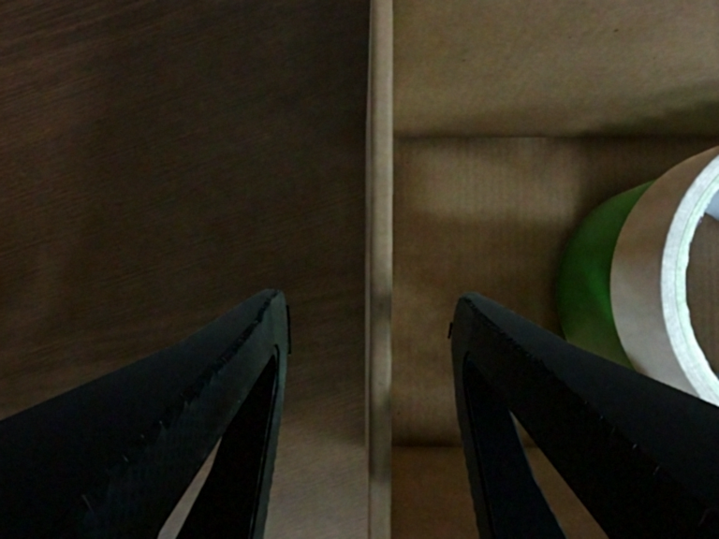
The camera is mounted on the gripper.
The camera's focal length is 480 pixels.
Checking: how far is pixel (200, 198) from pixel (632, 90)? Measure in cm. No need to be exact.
about 16 cm

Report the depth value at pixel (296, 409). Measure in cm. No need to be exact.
about 20 cm

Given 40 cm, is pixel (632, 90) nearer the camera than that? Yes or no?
yes

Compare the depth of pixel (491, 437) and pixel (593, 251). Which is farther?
pixel (593, 251)

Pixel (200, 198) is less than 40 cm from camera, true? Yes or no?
yes

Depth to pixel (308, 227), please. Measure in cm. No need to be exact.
about 20 cm

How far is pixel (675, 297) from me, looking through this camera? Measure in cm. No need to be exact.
about 12 cm

